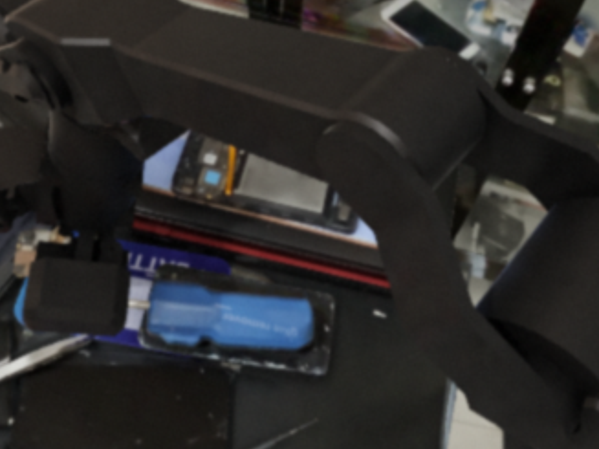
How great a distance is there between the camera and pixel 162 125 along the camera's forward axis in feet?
1.211

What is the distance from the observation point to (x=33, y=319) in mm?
420

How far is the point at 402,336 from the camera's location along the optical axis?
608mm

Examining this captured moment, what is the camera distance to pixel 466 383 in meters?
0.217

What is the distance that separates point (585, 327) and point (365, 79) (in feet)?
0.328

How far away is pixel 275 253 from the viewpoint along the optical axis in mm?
607

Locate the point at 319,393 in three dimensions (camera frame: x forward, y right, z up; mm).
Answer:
(577, 18, -143)

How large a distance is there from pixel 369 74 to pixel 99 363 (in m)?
0.434

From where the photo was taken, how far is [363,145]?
0.651ft

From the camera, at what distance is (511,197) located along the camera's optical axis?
124.1cm

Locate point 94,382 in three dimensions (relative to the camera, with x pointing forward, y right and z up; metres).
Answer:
(0.566, -0.168, -0.130)

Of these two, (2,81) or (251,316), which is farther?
(251,316)

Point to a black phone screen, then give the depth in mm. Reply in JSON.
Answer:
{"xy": [138, 409], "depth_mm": 557}

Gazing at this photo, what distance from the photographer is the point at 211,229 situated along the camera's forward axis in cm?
60.2

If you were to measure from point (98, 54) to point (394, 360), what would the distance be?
399 millimetres

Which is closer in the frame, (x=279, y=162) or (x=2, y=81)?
(x=279, y=162)
